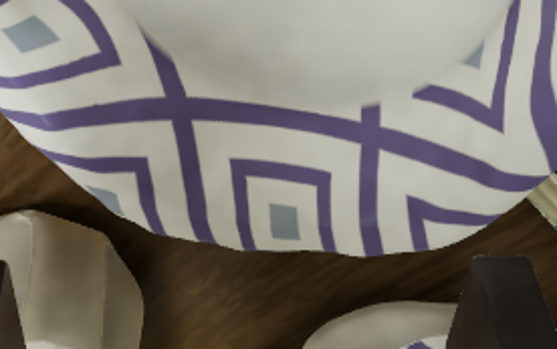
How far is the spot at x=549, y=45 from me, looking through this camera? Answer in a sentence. The photo places the spot at x=549, y=45 at a depth of 190 millimeters.
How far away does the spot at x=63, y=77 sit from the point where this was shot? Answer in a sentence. Seen from the camera, the spot at x=63, y=77 lies at a depth of 210 millimeters.
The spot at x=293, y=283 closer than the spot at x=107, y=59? no
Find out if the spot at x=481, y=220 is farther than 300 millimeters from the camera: no
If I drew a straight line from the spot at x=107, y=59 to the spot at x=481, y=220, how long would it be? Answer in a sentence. The estimated distance from the spot at x=481, y=220 to the spot at x=107, y=59 is 96 millimeters.
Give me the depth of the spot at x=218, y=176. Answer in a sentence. The distance from the camera to the spot at x=218, y=176 comes out to 229 millimeters.
